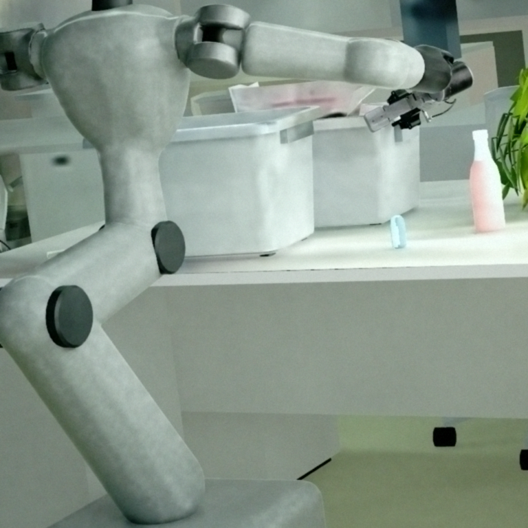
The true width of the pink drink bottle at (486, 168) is 0.2 ft.
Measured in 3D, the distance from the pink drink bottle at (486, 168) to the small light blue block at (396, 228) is 0.7 ft.
